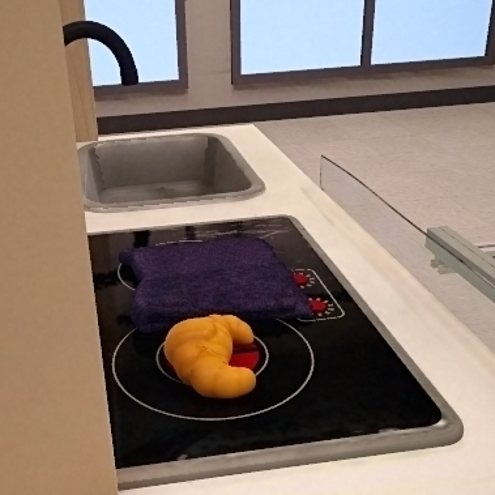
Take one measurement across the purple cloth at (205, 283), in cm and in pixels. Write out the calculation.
Actual size ~ 10.4 cm
Edges: (134, 290), (293, 275)
Apparent size = sqrt((293 - 134)**2 + (290 - 275)**2) = 160 px
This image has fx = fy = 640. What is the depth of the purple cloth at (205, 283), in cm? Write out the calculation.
Distance from the camera = focal length * actual size / apparent size = 640 * 10.4 / 160 = 41.6 cm
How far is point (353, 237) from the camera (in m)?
0.484
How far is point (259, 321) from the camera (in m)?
0.371
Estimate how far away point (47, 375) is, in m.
0.222
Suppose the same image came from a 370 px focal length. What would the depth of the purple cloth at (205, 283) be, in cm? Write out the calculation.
Distance from the camera = focal length * actual size / apparent size = 370 * 10.4 / 160 = 24.1 cm
